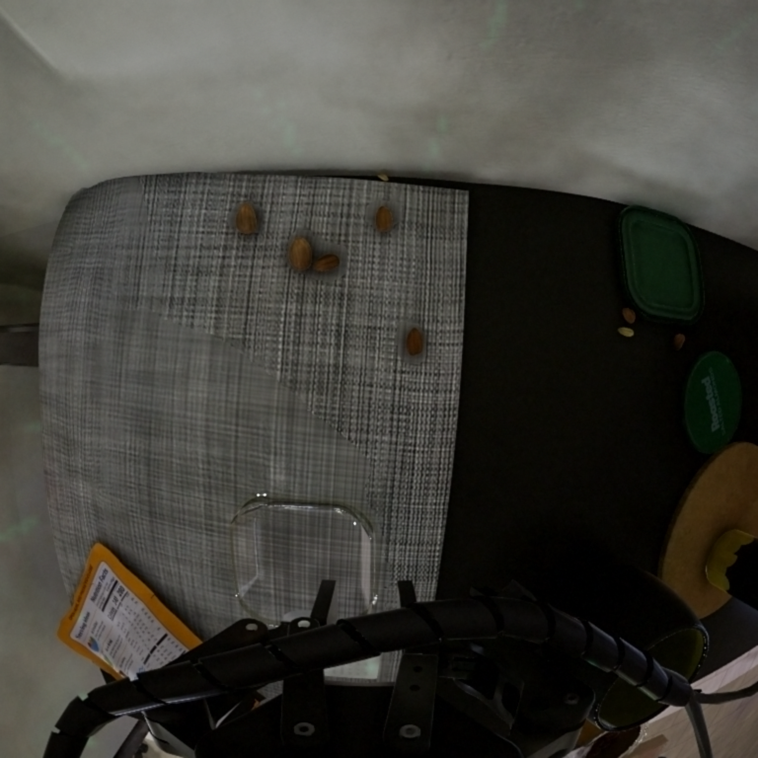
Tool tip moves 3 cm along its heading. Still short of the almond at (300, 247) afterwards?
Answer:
yes
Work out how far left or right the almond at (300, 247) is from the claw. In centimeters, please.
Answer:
4.4 cm left, approximately.
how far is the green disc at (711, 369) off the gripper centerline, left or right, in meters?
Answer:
0.286 m right or so.
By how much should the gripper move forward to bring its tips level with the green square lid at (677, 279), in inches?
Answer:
Roughly 2.9 in.
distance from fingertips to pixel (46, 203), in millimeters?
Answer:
397 mm from the fingertips.
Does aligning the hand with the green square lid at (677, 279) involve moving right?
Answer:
yes
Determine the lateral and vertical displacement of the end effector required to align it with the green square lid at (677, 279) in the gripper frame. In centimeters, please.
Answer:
The gripper should go 25.1 cm right and 18.8 cm up.
